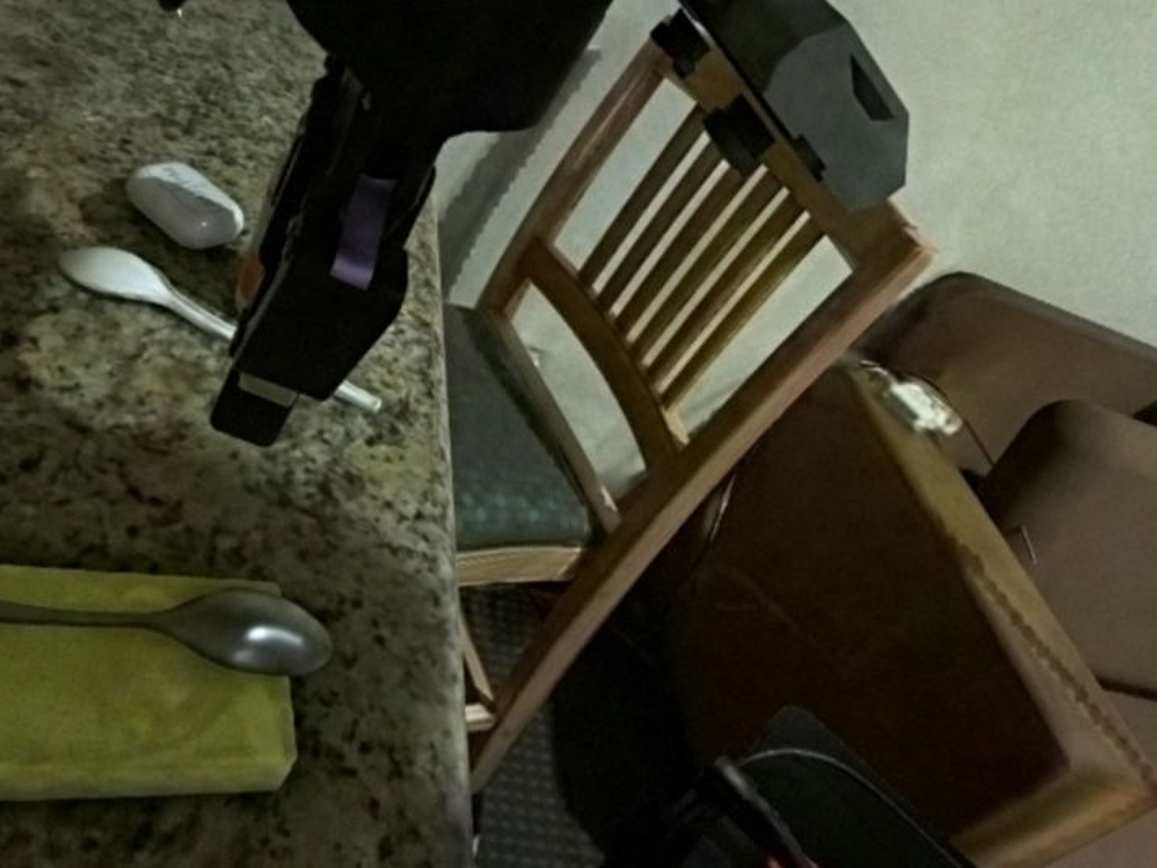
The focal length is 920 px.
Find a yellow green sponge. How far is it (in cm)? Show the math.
Pixel: (39, 702)
Endpoints: (84, 626), (84, 797)
Apparent size = 797 - 626 = 171 px
True size ≈ 5.0 cm
Depth = focal length × true size / apparent size = 920 × 5.0 / 171 = 26.9 cm
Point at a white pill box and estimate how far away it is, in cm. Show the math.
Pixel: (185, 209)
Endpoints: (140, 167), (228, 241)
Apparent size = √((228 - 140)² + (241 - 167)²) = 115 px
True size ≈ 5.9 cm
Depth = focal length × true size / apparent size = 920 × 5.9 / 115 = 47.2 cm
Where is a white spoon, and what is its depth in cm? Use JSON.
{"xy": [118, 276], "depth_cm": 43.1}
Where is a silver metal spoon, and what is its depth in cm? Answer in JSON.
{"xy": [278, 622], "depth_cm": 30.3}
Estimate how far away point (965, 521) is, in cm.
121.7
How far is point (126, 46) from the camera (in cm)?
62.8
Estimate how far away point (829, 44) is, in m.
0.184
